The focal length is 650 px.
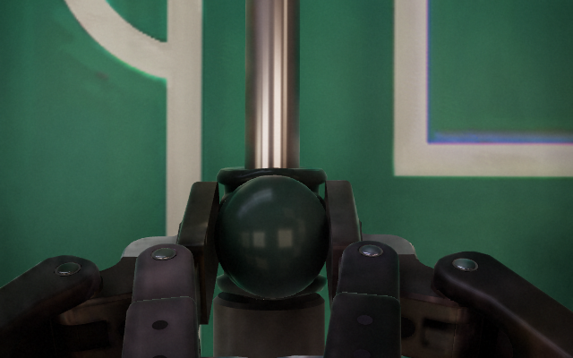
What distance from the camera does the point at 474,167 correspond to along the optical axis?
0.260 metres

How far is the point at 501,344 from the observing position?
0.129 meters

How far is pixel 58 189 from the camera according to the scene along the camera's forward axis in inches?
10.24

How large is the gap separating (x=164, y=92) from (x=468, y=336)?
17.0 centimetres

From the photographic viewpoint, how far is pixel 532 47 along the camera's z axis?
260 mm

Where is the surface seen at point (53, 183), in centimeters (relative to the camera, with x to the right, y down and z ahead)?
(-9.4, 0.2, 26.0)

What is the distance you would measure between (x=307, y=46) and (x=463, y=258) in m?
0.149

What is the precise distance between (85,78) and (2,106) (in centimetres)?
3.6

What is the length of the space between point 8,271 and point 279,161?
5.65 inches

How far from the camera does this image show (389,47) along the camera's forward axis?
10.25 inches

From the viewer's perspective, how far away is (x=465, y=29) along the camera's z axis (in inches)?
10.25

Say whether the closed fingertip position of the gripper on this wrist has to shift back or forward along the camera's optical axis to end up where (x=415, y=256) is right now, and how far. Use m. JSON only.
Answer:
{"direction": "back", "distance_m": 0.038}

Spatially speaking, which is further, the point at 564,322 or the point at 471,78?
the point at 471,78

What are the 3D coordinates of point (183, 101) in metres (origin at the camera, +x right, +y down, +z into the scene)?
(-0.042, -0.031, 0.260)

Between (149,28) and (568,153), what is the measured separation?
17.7cm

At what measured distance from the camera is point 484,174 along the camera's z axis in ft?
0.852

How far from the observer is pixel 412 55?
10.25 inches

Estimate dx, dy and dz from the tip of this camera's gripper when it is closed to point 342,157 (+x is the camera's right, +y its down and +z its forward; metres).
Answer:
(0.026, -0.018, 0.079)

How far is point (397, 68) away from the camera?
260 mm

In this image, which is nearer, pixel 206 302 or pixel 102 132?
pixel 206 302

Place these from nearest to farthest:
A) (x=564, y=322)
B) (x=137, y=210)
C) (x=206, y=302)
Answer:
1. (x=564, y=322)
2. (x=206, y=302)
3. (x=137, y=210)

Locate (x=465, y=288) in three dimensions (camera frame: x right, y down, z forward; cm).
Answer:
(3.4, 2.1, 12.3)

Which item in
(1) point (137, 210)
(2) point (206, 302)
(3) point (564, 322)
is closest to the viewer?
(3) point (564, 322)

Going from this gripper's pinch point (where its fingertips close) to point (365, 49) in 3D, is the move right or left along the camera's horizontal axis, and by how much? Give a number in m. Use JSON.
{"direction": "right", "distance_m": 0.036}

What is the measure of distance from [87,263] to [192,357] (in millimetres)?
43

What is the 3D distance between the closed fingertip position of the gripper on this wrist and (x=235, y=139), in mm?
85
